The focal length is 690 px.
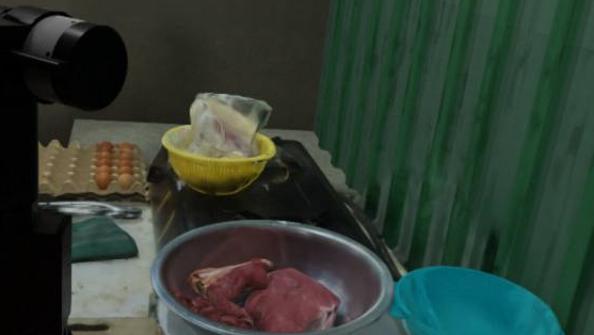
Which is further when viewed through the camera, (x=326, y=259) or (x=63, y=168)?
(x=63, y=168)

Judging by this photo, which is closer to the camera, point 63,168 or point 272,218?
point 272,218

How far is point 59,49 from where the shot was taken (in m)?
0.44

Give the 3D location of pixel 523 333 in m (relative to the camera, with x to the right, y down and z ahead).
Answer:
(0.295, 0.217, 0.916)

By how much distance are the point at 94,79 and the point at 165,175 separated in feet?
3.33

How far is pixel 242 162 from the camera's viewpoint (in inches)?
48.86

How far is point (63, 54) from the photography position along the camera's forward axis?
1.431 ft

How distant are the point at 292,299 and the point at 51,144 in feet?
3.36

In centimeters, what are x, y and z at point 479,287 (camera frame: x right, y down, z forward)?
(25.2, 16.6, 96.6)

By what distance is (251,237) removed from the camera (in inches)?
40.92

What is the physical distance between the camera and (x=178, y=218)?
4.015ft

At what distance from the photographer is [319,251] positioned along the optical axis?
1.03 m

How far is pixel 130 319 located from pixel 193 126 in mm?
538

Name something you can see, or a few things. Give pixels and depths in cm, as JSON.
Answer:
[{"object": "green cloth towel", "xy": [98, 245], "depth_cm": 127.2}, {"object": "yellow basket", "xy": [217, 176], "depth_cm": 125.3}, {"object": "egg tray", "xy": [59, 175], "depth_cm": 156.3}]

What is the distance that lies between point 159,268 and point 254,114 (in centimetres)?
54.4

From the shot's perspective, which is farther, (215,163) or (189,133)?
(189,133)

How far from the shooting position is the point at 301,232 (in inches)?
40.95

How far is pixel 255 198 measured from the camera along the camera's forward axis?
4.340ft
